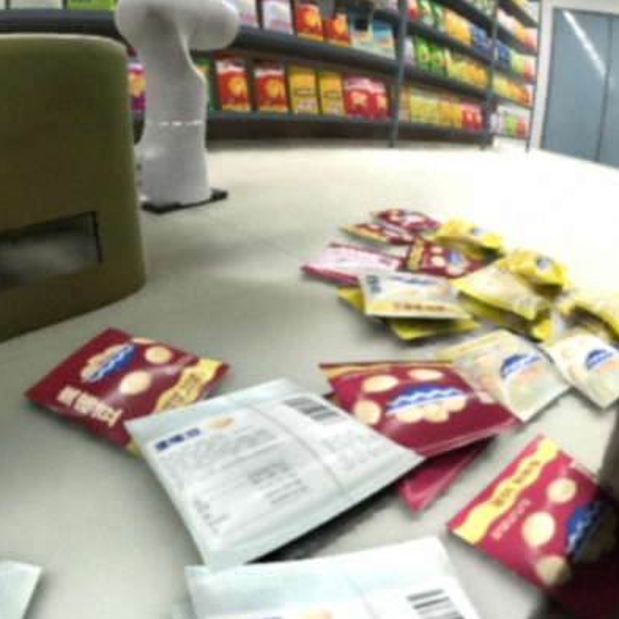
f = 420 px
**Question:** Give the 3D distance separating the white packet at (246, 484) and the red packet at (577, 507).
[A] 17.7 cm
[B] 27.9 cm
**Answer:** [A]

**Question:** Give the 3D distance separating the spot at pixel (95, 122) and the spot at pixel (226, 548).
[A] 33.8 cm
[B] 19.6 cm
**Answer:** [A]

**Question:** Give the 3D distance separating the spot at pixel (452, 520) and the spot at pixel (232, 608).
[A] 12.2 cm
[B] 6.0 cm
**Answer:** [A]

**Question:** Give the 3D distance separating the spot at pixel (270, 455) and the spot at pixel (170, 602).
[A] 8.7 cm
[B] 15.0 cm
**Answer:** [A]

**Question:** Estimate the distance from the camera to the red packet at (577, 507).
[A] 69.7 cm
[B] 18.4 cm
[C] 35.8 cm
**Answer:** [B]

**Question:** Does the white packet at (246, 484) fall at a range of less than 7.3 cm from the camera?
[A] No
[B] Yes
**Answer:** [A]

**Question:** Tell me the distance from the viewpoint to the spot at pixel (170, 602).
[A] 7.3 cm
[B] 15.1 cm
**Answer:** [B]

